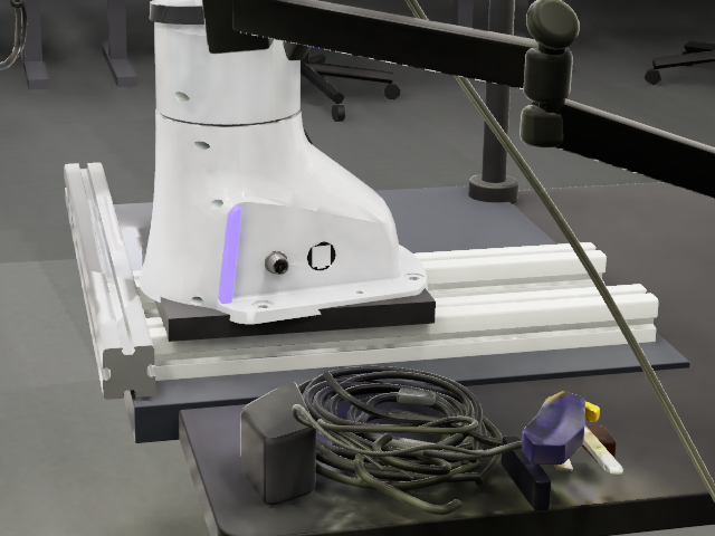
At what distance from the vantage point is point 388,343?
1.24 m

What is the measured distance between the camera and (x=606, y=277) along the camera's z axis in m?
1.45

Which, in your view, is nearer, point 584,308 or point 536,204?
point 584,308

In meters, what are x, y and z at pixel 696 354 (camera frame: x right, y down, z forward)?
(0.270, 0.069, 1.280)

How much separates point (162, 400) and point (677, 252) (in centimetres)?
57.8

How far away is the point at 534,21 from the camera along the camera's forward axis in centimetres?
74.3

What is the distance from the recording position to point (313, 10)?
2.722 feet

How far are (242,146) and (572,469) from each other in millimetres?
343

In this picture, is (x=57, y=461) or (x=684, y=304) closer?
(x=684, y=304)

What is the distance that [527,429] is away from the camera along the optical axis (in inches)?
39.18

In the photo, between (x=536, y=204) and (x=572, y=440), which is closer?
(x=572, y=440)

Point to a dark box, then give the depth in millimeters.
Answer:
[265, 462], 1015 millimeters

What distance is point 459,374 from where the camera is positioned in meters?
1.22

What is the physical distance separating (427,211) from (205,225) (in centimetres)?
46.3

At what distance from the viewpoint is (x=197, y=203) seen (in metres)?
1.19

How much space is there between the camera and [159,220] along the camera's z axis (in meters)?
1.22

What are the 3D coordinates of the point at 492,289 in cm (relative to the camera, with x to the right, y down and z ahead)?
(11.4, 1.9, 136.6)

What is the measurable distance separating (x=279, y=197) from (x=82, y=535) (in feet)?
4.99
